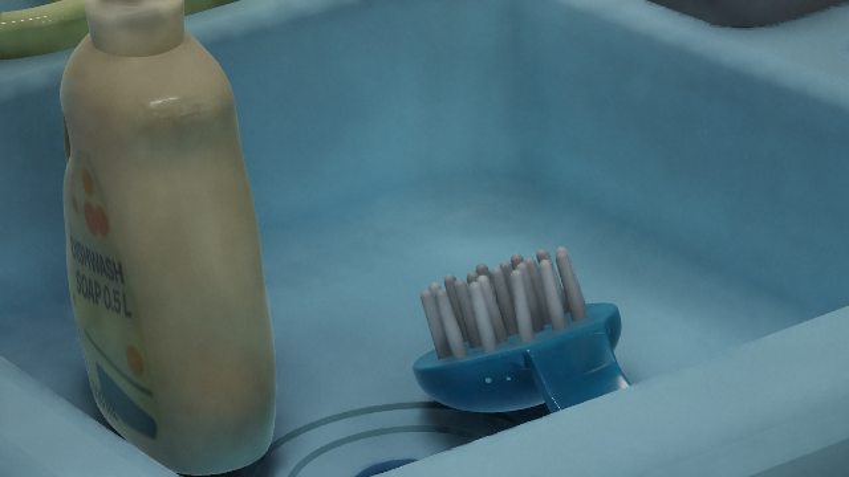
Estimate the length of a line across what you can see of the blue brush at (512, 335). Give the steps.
True size ~ 3.5 cm
Opposite edges: (435, 347), (620, 320)
Apparent size = sqrt((620 - 435)**2 + (347 - 320)**2) = 187 px
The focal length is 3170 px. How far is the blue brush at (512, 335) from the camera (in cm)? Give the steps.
Depth = focal length * true size / apparent size = 3170 * 3.5 / 187 = 59.3 cm
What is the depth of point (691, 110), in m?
0.621
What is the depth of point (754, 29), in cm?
61.7
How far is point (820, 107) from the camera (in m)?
0.586
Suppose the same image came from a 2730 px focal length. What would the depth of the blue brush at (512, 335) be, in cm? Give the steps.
Depth = focal length * true size / apparent size = 2730 * 3.5 / 187 = 51.1 cm
